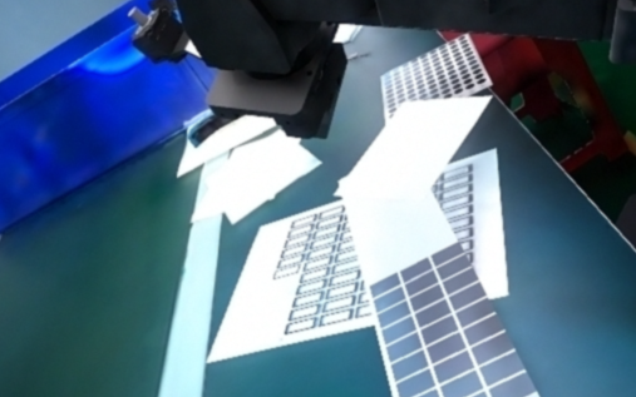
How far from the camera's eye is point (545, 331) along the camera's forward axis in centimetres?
35.5

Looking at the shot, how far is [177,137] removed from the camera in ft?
3.275

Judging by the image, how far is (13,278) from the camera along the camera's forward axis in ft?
2.911

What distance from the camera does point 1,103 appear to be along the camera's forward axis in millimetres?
1299

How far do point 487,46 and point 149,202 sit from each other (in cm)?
88.5

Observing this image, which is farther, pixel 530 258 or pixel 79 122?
pixel 79 122

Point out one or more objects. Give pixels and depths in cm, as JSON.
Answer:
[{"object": "white paper sheet", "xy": [413, 150], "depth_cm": 57.7}, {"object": "white frame sticker sheet", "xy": [329, 277], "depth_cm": 49.9}, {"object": "round sticker sheet", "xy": [429, 69], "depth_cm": 69.9}, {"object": "rectangular label sheet", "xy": [452, 324], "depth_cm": 39.1}]

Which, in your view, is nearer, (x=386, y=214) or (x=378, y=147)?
(x=386, y=214)

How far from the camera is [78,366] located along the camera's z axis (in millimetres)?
605

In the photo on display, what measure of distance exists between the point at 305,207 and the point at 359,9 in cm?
33.0

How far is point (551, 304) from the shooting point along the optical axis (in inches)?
14.45

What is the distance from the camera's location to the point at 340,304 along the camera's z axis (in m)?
0.465

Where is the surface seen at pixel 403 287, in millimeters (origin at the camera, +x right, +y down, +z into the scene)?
(62, 65, 442)

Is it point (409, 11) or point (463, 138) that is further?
point (463, 138)

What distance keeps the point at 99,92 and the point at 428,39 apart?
51.1 centimetres

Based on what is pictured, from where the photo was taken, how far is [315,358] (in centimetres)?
43.8

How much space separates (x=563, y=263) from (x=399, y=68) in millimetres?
415

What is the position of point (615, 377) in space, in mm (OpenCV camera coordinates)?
(154, 93, 312)
